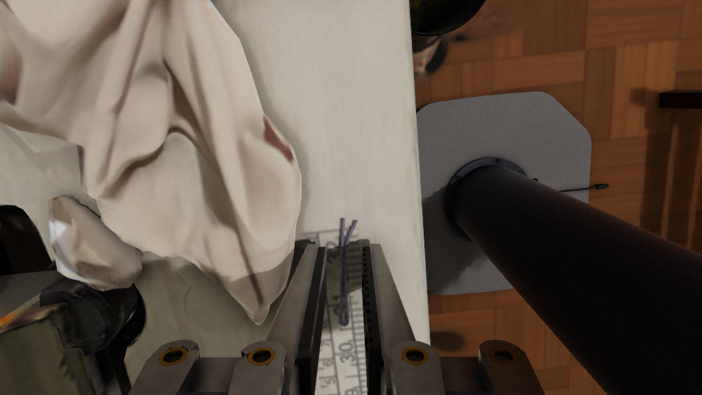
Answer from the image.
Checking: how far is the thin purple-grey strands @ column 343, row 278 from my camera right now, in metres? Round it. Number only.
0.17
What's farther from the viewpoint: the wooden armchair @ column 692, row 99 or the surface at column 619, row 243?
wooden armchair @ column 692, row 99
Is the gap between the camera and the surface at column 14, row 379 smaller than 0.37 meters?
yes
